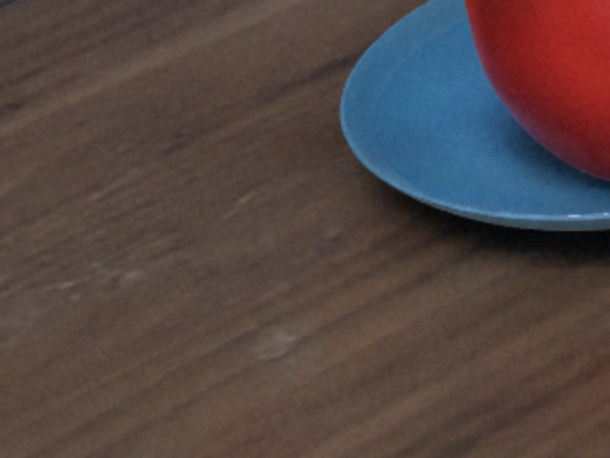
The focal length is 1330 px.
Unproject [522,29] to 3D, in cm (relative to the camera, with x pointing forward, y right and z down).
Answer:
(20.5, 3.3, -3.0)

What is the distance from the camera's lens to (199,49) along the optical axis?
0.314m

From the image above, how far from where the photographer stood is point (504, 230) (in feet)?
0.739

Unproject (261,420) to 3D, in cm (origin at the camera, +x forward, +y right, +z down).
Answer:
(19.9, -0.6, 2.9)

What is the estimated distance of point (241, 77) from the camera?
0.973 feet

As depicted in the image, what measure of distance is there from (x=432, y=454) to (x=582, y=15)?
0.223 ft

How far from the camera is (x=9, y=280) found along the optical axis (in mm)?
249

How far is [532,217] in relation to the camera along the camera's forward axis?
205mm

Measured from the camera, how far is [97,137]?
0.289m

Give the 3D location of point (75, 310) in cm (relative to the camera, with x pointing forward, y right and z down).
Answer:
(23.6, -4.1, 1.4)

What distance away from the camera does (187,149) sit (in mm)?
275

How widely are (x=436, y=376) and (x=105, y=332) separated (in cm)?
6.2

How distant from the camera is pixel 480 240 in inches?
8.84

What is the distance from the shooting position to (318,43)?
302mm

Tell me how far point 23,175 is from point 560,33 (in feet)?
0.423
